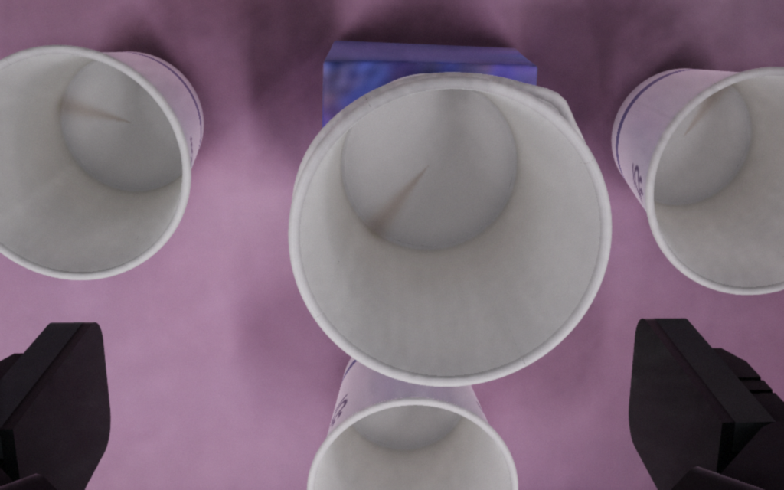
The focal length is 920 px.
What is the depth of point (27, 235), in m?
0.30
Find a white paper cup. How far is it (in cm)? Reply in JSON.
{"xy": [124, 147], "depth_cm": 36.2}
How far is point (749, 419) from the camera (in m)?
0.11
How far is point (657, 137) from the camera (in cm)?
29.9
